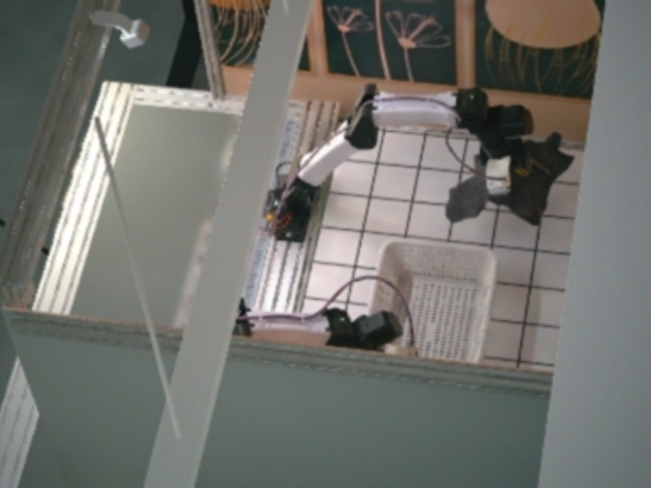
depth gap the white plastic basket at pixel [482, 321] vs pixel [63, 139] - 0.78 m.
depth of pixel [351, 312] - 4.55 m.
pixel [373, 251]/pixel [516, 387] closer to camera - Pixel [516, 387].
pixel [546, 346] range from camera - 4.46 m.
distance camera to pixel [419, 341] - 4.48 m.
